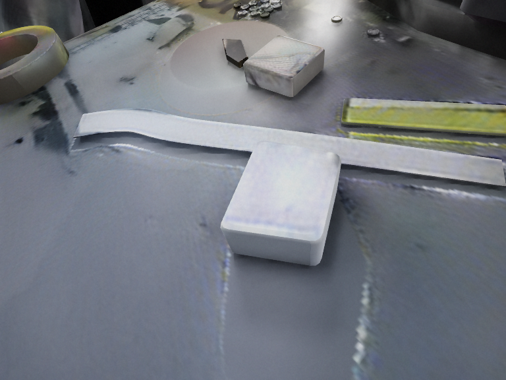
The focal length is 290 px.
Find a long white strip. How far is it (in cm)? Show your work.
Location: (199, 132)
Endpoints: (80, 119), (503, 168)
Size in pixels = √((503 − 80)² + (168 − 119)²) = 426 px
True size ≈ 28.8 cm
Depth = focal length × true size / size in pixels = 290 × 28.8 / 426 = 19.6 cm
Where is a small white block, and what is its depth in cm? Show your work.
Location: (278, 187)
Endpoints: (269, 259), (289, 145)
Size in pixels = √((289 − 269)² + (259 − 145)²) = 116 px
True size ≈ 5.9 cm
Depth = focal length × true size / size in pixels = 290 × 5.9 / 116 = 14.8 cm
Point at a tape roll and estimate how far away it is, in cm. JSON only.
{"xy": [14, 82], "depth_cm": 26.9}
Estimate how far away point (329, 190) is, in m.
0.133
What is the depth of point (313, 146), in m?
0.183
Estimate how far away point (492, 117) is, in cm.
17.8
